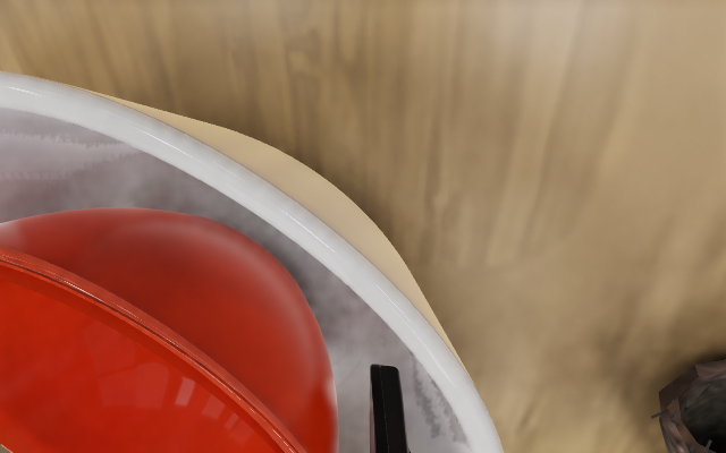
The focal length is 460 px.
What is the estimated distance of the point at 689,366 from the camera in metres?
0.110

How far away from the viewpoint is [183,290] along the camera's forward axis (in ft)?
0.258

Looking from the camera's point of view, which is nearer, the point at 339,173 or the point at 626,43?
the point at 626,43

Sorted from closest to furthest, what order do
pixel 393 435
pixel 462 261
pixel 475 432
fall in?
pixel 475 432 < pixel 393 435 < pixel 462 261

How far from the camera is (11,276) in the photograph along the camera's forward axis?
0.232ft

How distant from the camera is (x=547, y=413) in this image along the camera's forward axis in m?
0.135

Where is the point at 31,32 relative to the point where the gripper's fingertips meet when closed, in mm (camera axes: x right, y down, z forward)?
(-81, -90, 1)

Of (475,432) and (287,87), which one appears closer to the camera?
(475,432)

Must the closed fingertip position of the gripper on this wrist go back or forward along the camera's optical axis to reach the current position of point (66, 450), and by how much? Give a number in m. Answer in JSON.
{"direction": "forward", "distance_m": 0.024}

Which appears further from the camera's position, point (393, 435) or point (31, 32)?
point (31, 32)

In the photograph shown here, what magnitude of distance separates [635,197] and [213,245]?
8.7 centimetres

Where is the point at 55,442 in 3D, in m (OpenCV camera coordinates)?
(-0.092, 0.065, 0.137)

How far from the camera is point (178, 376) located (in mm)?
156

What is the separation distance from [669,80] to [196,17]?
93 mm

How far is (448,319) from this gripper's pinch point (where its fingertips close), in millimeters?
33

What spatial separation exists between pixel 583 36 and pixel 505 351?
8.3 cm

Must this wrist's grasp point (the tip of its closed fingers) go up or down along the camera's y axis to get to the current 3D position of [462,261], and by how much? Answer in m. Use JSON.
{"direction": "up", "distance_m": 0.032}

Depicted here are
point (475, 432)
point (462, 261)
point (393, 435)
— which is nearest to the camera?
point (475, 432)

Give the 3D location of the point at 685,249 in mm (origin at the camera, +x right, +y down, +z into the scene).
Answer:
(66, 5, 94)

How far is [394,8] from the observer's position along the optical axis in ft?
0.281

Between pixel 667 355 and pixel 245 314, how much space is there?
0.327 feet

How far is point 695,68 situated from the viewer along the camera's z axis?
0.250 ft

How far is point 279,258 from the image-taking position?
0.414 ft

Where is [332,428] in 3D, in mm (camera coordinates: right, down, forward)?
(-6, 43, 96)

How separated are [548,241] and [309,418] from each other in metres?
0.064

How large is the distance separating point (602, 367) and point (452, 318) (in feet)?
0.131

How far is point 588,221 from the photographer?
97 mm
